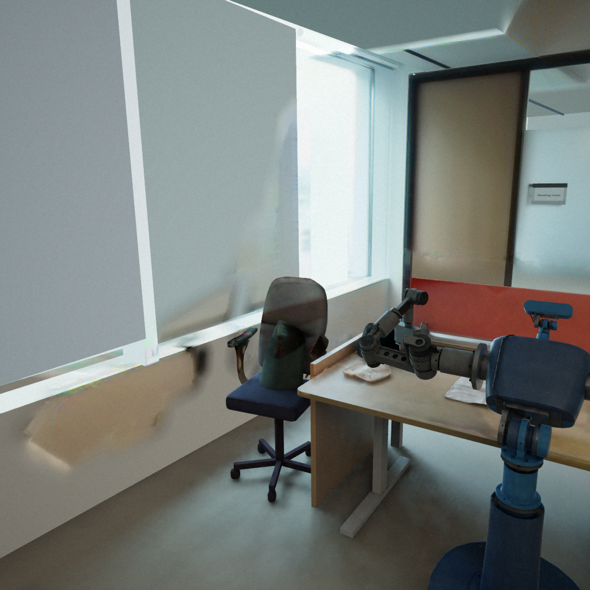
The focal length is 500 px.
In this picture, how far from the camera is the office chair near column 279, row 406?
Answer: The camera is 2.56 m from the office chair near column 279, row 406.
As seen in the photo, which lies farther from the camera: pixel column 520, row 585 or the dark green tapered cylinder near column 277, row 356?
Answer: The dark green tapered cylinder near column 277, row 356 sits farther back.
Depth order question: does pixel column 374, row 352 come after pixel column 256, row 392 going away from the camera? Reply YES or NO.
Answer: NO
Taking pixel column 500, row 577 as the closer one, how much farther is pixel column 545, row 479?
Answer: Pixel column 545, row 479 sits 1.22 m further back.
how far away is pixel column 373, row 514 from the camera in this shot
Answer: I'd say 2.56 m.
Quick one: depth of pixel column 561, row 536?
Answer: About 2.38 m.
